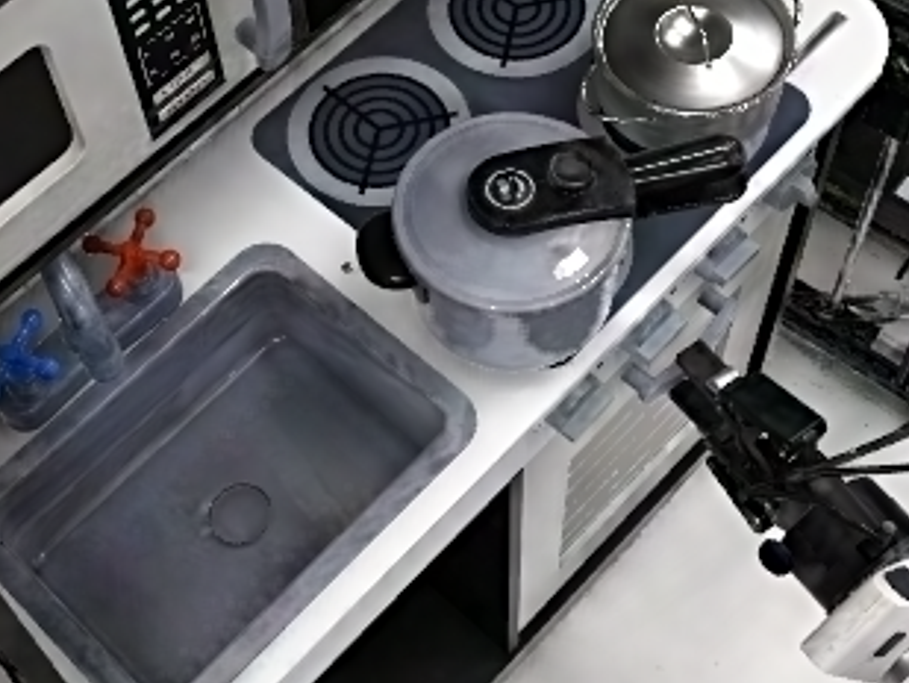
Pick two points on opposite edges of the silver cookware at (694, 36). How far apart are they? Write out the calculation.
Physical size ≈ 12.0 cm
Endpoints: (591, 36), (796, 36)
Size in pixels = 796 - 591 = 205 px
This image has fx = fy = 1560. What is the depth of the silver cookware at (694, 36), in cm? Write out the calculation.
Distance = focal length * physical size / size in pixels = 1560 * 12.0 / 205 = 91.3 cm
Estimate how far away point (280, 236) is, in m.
0.964
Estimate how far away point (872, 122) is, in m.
1.174
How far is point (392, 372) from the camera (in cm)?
90.8
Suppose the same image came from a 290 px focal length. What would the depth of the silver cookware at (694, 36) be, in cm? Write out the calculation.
Distance = focal length * physical size / size in pixels = 290 * 12.0 / 205 = 17.0 cm
